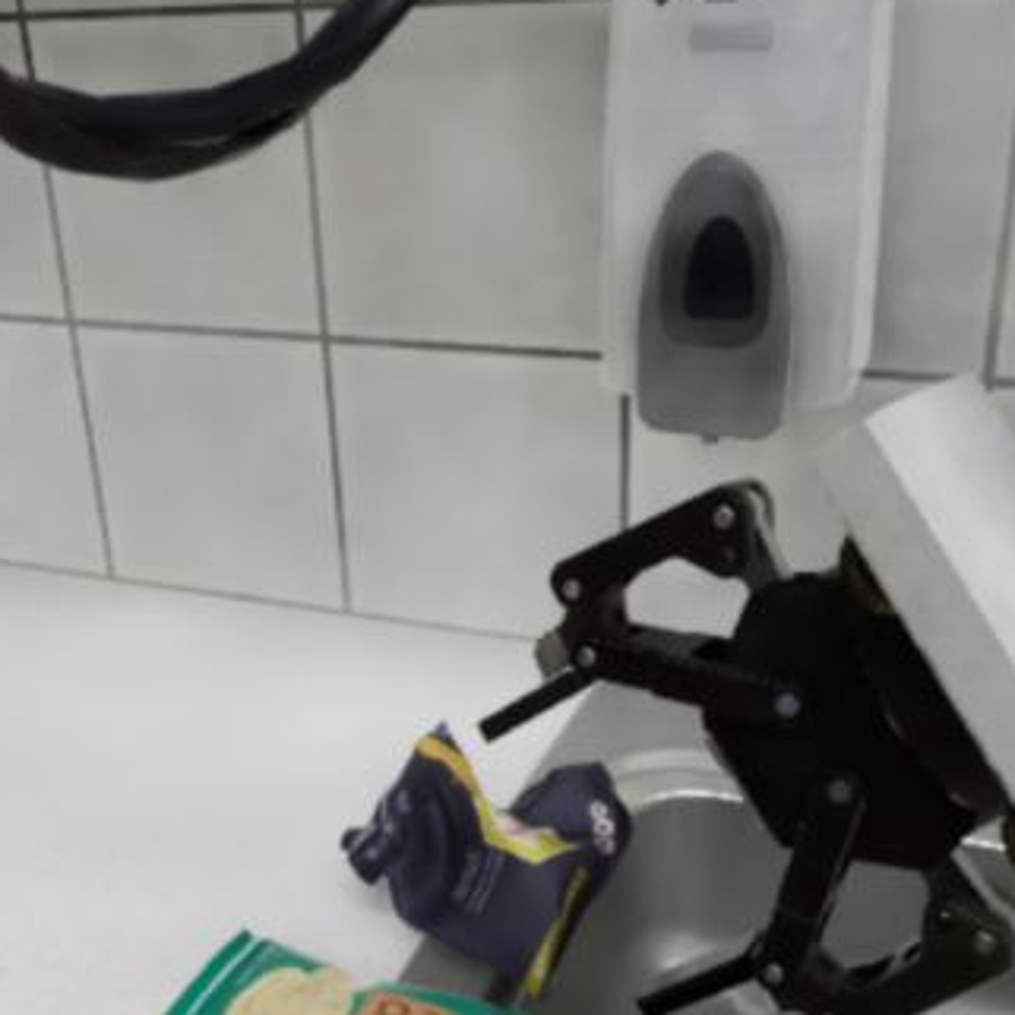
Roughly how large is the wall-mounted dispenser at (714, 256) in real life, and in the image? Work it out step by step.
Actual size ≈ 14.8 cm
Edges: (714, 151), (714, 445)
Apparent size = 445 - 151 = 294 px
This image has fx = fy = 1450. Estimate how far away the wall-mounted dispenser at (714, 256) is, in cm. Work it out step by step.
Distance = focal length * actual size / apparent size = 1450 * 14.8 / 294 = 73.0 cm
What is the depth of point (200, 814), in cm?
82.2
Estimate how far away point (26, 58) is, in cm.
95.3
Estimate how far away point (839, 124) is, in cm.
68.7
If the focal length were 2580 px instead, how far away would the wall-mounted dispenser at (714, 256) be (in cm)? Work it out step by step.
Distance = focal length * actual size / apparent size = 2580 * 14.8 / 294 = 129.9 cm
